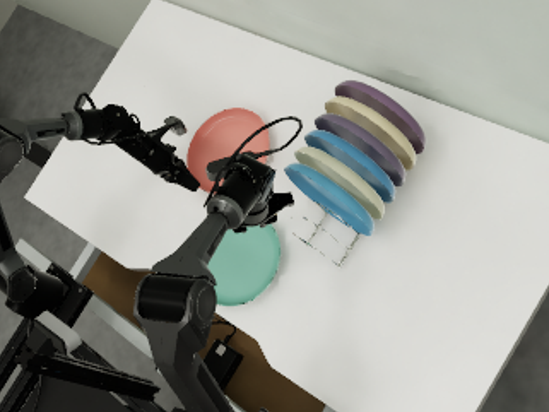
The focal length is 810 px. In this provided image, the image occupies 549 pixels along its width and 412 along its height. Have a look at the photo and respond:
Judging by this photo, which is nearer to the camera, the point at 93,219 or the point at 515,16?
the point at 515,16

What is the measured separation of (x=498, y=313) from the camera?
1.38m

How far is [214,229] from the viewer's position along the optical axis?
1.12m

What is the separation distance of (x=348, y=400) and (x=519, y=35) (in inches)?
27.31

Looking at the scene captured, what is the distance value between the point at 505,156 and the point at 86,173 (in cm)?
95.9

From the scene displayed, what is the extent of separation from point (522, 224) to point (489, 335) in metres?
0.20

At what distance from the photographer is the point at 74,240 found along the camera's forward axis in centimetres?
284.2

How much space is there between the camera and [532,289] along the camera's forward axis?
136.5 cm

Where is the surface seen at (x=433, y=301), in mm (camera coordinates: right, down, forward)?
(276, 166, 1430)

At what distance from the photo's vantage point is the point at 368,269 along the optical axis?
4.930 feet

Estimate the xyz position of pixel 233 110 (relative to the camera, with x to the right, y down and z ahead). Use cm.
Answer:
(-8.9, -20.7, 173.8)

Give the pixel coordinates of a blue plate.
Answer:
[315,185]

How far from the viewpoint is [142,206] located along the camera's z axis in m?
1.78

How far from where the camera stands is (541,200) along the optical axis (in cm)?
140.7

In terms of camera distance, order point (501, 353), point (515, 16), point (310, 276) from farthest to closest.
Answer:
point (310, 276) → point (501, 353) → point (515, 16)

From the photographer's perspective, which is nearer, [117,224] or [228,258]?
[228,258]

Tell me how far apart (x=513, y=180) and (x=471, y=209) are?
89 mm

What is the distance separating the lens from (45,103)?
10.335 feet
